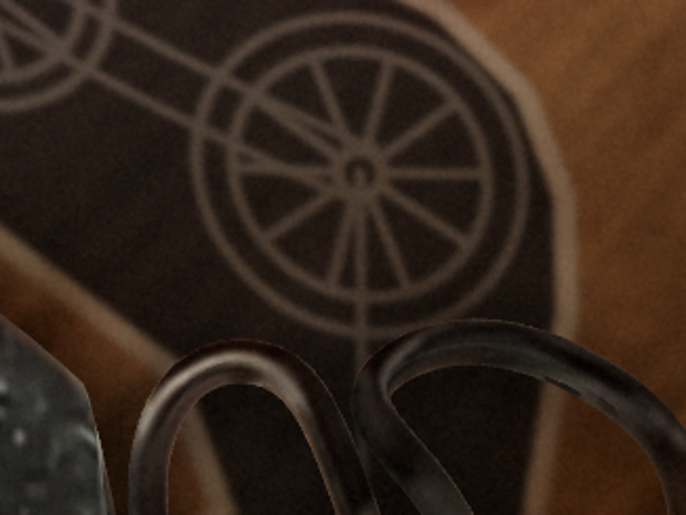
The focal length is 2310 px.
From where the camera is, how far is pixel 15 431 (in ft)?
1.016

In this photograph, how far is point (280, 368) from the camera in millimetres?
323

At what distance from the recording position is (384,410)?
321mm

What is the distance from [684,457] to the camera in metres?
0.319

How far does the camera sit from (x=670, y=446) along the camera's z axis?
1.049ft

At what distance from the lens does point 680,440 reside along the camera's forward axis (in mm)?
320

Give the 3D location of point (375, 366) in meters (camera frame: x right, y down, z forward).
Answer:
(0.005, 0.015, 0.324)

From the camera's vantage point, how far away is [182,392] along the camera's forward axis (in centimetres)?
32.1

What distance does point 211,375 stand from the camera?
0.323 meters

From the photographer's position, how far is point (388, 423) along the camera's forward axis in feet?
1.051
